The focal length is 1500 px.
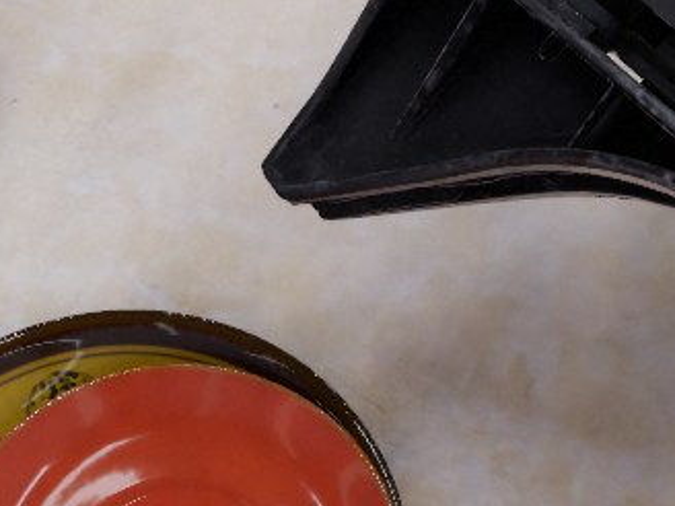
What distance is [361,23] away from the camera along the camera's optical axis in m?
0.357

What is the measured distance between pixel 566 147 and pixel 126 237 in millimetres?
167

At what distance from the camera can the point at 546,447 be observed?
431 mm

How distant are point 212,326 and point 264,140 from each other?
0.081 m

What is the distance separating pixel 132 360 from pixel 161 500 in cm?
4.2

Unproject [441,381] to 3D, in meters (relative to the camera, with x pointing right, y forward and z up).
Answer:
(0.031, 0.441, -0.038)

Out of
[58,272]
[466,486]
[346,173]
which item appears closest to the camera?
[346,173]

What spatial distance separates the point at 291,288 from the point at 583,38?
156 mm

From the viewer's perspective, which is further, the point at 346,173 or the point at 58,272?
the point at 58,272

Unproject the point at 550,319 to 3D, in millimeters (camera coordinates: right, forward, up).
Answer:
(65, 452, -20)

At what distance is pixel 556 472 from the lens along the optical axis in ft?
1.402

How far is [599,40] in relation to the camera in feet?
1.080

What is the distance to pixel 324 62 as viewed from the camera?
49.8 cm

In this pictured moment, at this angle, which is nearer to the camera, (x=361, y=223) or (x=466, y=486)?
(x=466, y=486)

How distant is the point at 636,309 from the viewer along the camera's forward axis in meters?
0.454

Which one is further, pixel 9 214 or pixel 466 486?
pixel 9 214

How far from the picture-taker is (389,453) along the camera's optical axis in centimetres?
42.9

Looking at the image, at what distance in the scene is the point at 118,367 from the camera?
42.7cm

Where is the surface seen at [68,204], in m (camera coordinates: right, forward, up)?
(-0.083, 0.468, 0.015)

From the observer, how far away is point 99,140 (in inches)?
18.90

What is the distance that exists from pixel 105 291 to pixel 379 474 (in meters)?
0.106

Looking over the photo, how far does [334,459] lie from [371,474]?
0.038 ft

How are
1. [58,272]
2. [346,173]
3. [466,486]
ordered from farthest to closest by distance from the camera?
[58,272] > [466,486] > [346,173]
